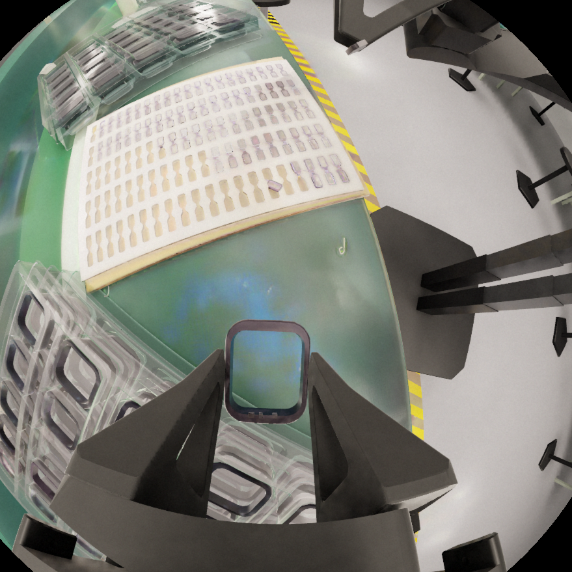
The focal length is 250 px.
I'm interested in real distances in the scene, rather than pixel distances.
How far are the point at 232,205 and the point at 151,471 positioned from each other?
0.730 ft

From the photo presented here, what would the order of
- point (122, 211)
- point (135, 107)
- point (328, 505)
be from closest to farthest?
point (328, 505) < point (122, 211) < point (135, 107)

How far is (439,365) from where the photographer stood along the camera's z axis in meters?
0.84

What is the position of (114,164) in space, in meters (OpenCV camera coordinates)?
(-0.199, -0.149, 0.221)

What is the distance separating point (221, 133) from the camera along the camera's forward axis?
232 millimetres

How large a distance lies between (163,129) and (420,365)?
1030mm

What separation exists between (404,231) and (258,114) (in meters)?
0.83

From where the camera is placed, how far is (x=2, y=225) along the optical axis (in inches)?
8.14

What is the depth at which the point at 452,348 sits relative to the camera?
85.7 centimetres

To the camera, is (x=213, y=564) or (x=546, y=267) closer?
(x=213, y=564)

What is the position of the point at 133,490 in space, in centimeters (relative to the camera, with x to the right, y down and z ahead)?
(-2.7, 3.6, 2.7)

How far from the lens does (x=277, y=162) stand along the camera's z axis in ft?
0.76

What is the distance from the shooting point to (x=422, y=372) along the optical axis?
0.83 m

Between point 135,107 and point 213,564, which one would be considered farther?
point 135,107

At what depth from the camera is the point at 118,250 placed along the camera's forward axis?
0.21m

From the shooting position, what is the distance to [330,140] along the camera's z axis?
23.9 cm

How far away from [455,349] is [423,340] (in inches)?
7.24

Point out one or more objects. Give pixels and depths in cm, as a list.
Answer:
- white slotted parts board [164,209]: 21.7 cm
